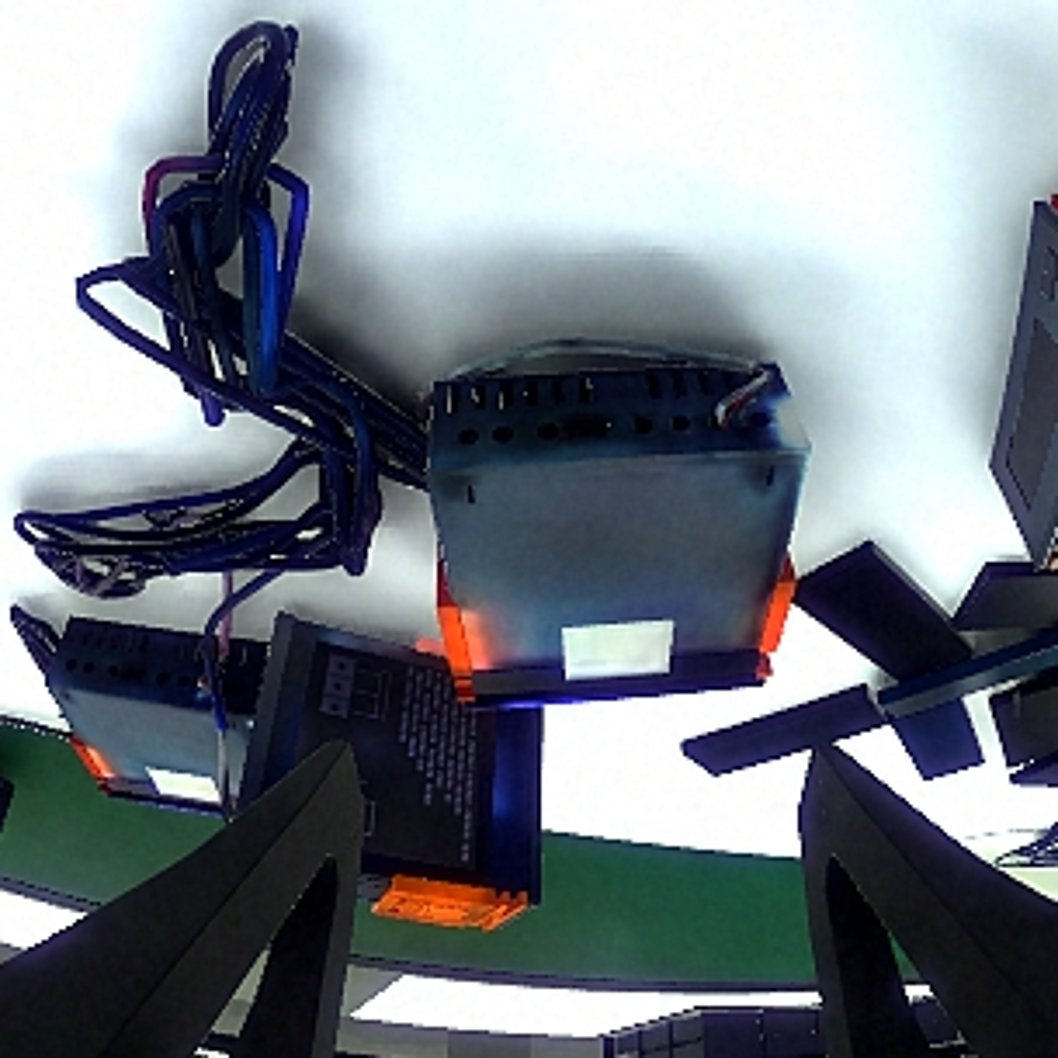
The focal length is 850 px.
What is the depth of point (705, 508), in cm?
16.6
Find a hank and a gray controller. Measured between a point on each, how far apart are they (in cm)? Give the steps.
Hank: pixel (268, 88), depth: about 10.4 cm
Gray controller: pixel (535, 560), depth: about 17.3 cm
Gap across the image: about 7.7 cm
Depth gap = 17.3 - 10.4 = 6.9 cm
Total distance = sqrt(gap across the image^2 + depth gap^2) = sqrt(7.7^2 + 6.9^2) = 10.3 cm
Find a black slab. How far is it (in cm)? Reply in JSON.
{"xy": [841, 601], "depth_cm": 23.3}
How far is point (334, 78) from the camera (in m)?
0.125
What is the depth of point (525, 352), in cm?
16.7
